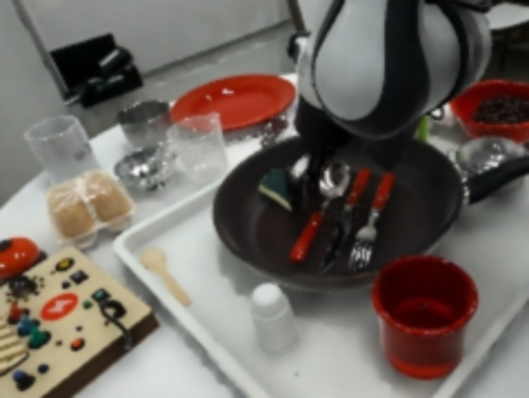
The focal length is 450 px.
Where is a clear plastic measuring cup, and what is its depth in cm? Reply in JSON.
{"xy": [187, 134], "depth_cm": 73.6}
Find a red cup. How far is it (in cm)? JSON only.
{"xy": [418, 323], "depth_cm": 46.2}
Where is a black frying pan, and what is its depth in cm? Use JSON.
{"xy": [418, 225], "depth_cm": 57.5}
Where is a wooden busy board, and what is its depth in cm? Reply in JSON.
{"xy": [65, 327], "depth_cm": 48.4}
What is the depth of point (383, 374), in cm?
42.4
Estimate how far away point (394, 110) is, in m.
0.329
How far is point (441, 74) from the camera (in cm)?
34.7
